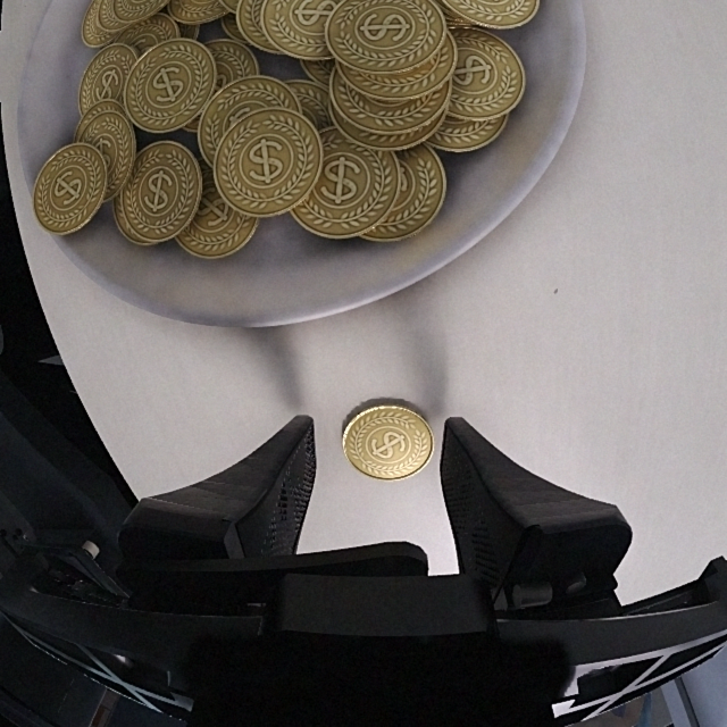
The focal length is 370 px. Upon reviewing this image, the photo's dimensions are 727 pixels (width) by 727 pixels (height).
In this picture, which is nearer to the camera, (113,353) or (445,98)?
(445,98)

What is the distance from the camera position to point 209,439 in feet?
0.473

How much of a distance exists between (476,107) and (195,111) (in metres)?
0.085

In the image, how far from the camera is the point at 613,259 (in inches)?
4.16

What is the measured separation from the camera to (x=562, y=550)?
2.00 inches

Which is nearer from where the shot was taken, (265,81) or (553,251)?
(265,81)

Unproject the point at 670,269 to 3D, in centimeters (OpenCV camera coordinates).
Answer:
(11.5, -3.5, 10.4)

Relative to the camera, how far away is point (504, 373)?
0.408 ft

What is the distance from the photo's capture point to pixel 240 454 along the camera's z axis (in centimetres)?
14.6

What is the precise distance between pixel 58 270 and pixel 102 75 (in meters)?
0.083

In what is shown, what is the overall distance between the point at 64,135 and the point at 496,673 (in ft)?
0.625

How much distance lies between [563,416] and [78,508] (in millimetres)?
232

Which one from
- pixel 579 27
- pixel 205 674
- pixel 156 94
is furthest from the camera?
pixel 156 94

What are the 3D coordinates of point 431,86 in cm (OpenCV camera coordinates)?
(1.8, -7.4, 8.0)

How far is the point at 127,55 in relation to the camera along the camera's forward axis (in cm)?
7.9

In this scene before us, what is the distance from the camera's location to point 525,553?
53 mm

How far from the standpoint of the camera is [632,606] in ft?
0.173
